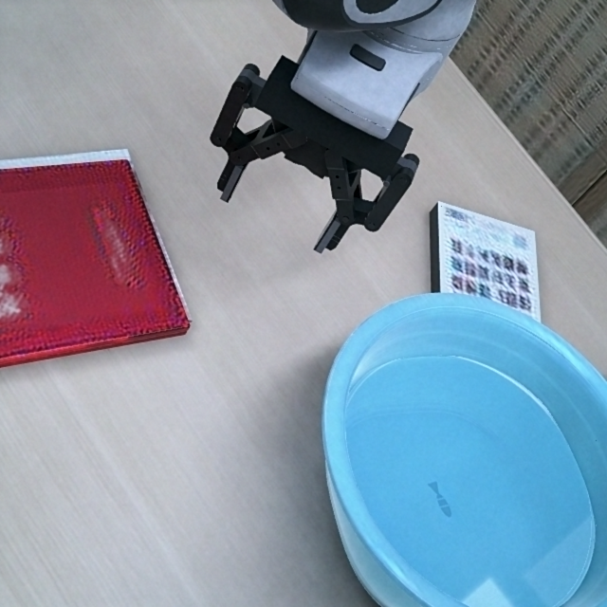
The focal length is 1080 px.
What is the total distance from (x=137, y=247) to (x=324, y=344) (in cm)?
16.3

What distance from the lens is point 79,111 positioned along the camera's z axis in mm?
873

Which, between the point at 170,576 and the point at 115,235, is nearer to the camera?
the point at 170,576

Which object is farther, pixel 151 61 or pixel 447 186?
pixel 447 186

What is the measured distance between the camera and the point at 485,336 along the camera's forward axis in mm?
814

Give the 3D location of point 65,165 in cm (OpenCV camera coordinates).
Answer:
(-18.1, -10.5, 82.3)

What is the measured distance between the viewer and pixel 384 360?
79.1 centimetres

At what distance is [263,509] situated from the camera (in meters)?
0.747

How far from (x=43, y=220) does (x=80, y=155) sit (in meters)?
0.079

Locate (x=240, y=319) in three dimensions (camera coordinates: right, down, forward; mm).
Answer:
(-48, 12, 826)

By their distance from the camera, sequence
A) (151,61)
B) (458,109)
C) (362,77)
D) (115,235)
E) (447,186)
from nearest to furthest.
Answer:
(362,77), (115,235), (151,61), (447,186), (458,109)

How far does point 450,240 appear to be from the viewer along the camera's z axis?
3.069 ft

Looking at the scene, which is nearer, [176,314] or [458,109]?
[176,314]

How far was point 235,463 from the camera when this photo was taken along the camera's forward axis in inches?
29.84

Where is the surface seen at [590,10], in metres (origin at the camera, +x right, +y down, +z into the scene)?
(0.353, -0.360, 1.333)

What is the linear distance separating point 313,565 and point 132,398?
0.556 feet

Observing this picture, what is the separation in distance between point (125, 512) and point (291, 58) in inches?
19.07

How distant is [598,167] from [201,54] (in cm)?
64.6

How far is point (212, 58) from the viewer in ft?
3.172

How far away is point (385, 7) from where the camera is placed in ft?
1.821

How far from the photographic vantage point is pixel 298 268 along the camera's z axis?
34.44 inches

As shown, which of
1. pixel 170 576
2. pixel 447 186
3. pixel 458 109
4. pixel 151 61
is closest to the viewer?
pixel 170 576

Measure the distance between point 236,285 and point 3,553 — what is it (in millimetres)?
278
